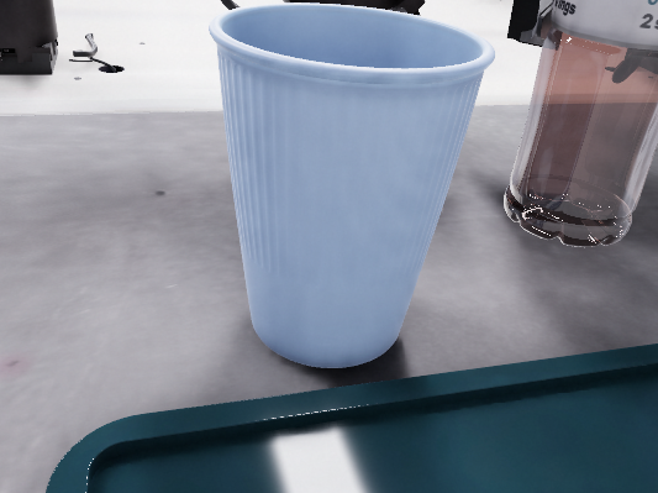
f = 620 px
The true length of the blue cup at 317,200, not its pixel size, is 11.9 cm.
To grasp the blue cup at 317,200, the gripper must open about 6.8 cm.
